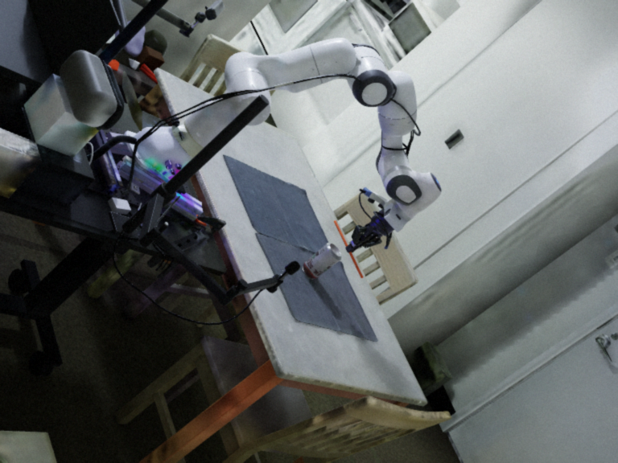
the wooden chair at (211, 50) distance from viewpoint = 3.38m
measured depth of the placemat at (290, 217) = 3.24m
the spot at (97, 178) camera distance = 2.50m
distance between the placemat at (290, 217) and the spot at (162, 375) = 0.67m
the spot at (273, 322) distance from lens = 2.70m
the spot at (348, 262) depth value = 3.38m
